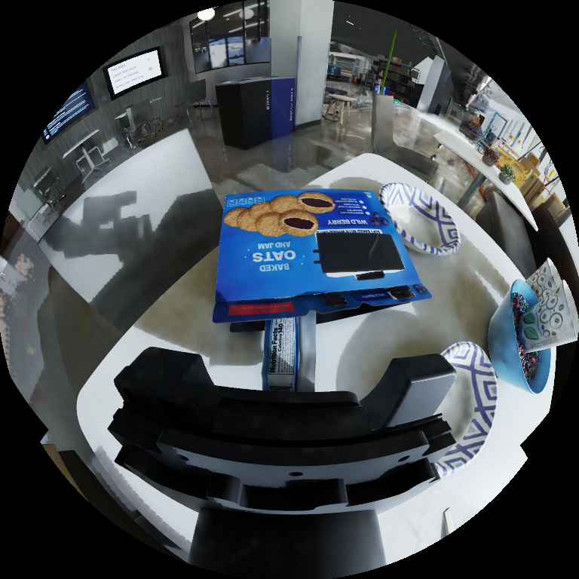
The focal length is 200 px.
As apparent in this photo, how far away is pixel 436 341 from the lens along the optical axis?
0.191m

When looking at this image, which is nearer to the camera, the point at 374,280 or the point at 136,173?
the point at 374,280

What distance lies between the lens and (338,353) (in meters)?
0.185

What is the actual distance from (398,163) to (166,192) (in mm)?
1330

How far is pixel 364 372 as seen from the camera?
0.178 m

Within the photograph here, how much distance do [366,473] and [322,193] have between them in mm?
257

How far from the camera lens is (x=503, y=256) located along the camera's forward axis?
269mm

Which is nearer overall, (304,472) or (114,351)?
(304,472)

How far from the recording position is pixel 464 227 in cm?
28.9

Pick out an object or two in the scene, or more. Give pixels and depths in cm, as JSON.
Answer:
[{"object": "blue snack box", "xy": [329, 251], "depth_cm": 18.4}, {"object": "chair", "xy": [387, 143], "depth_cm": 115.3}, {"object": "blue bowl", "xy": [500, 335], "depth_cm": 15.4}]

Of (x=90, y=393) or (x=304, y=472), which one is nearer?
(x=304, y=472)

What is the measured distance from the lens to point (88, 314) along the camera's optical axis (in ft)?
3.032

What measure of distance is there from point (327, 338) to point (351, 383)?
0.169 ft

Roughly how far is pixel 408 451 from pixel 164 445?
0.136ft

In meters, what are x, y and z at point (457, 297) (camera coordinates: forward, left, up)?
(0.218, -0.241, -0.011)

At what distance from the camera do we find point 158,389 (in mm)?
33

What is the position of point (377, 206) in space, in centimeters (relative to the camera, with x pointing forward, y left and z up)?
(22.4, -11.1, 10.4)

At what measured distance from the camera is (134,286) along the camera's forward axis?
1.270 ft
